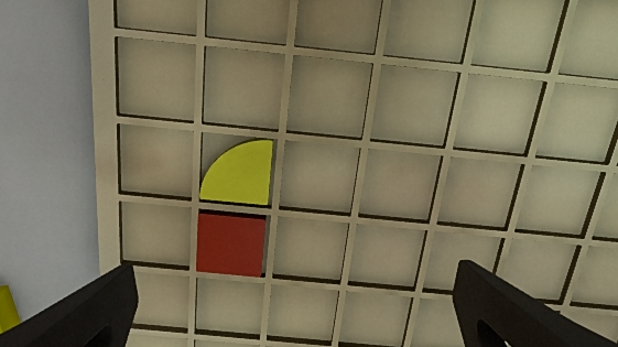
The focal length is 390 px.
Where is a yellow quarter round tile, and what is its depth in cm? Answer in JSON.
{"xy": [230, 175], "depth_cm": 13.7}
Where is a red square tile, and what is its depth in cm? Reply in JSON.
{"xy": [234, 247], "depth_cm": 14.5}
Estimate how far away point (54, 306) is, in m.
0.080
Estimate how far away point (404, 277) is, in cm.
15.2
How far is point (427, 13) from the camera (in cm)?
12.6
